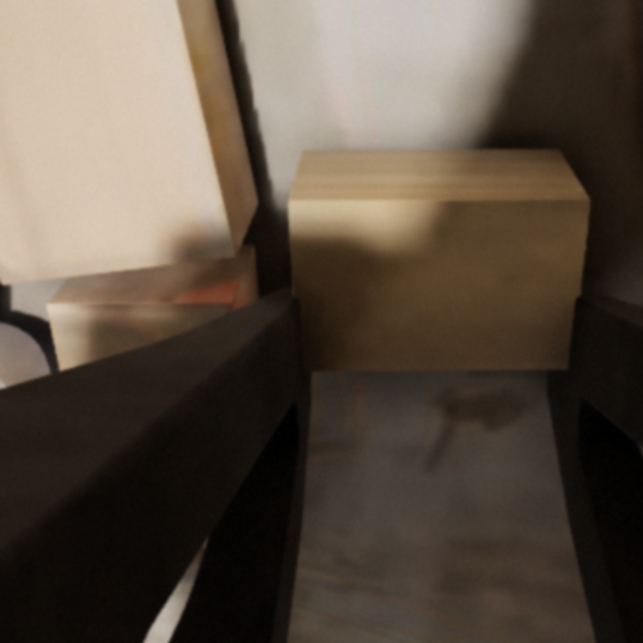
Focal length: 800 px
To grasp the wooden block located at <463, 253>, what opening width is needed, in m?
0.030 meters
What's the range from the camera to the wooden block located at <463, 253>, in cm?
8.1 centimeters
